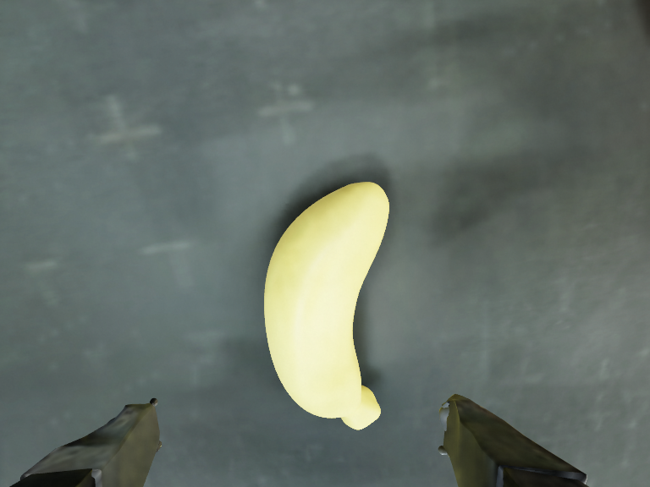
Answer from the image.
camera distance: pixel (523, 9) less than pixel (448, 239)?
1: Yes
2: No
1
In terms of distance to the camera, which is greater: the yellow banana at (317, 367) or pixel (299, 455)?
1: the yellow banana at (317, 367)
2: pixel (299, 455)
2
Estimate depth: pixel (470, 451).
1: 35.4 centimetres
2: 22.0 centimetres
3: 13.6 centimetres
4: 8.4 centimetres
4
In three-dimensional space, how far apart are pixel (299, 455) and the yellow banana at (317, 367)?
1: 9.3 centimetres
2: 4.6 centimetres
1
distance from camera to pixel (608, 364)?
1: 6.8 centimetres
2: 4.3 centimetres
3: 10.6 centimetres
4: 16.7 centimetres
4
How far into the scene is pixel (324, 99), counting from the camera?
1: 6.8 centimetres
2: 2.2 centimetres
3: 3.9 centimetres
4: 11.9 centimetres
4
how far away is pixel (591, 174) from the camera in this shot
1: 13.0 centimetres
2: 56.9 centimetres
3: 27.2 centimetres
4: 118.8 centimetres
1
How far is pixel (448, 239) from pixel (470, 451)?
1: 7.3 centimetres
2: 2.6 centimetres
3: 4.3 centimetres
1
